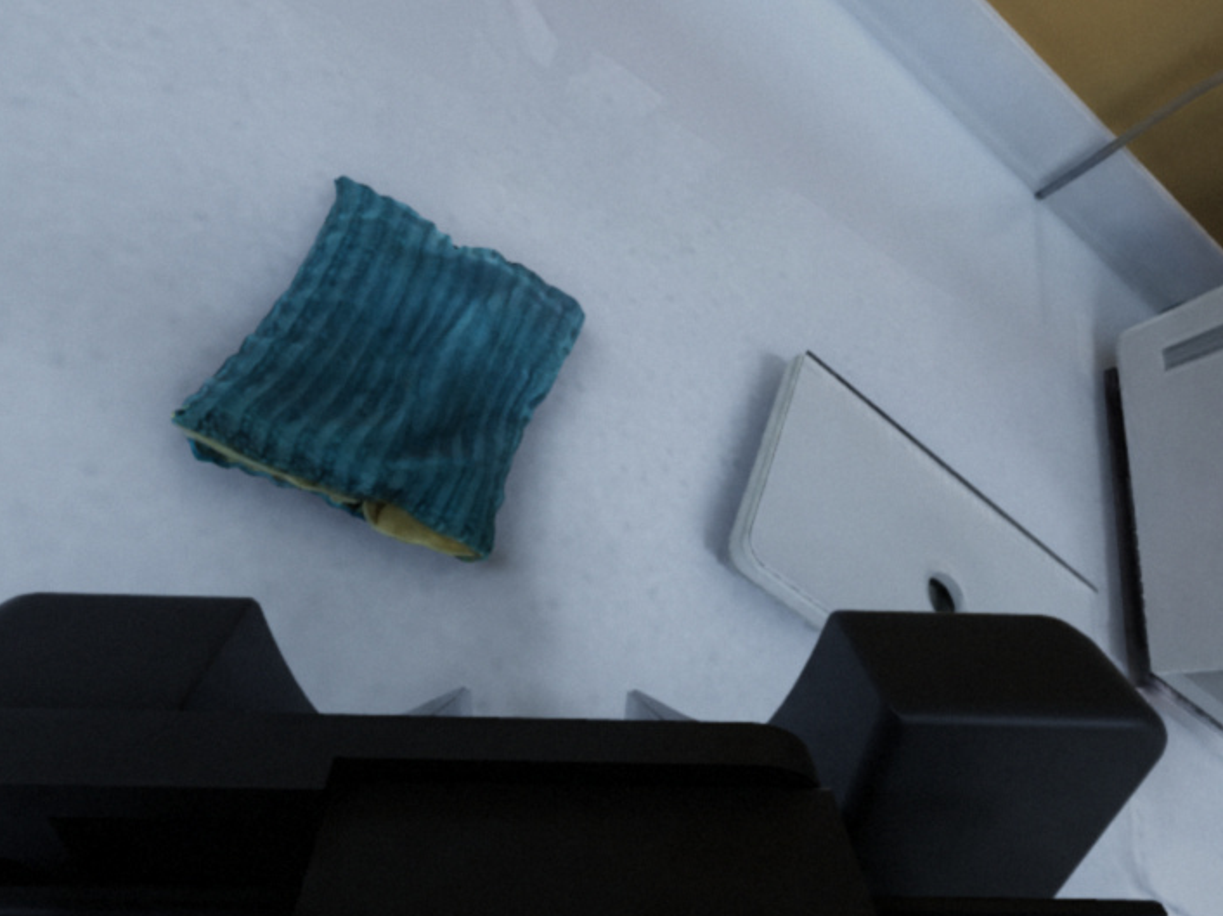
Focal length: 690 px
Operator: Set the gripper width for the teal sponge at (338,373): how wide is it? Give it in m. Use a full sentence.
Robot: The teal sponge at (338,373) is approximately 0.077 meters in width.
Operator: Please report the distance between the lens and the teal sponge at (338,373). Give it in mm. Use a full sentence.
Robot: Measured from the camera, the teal sponge at (338,373) is 178 millimeters away.
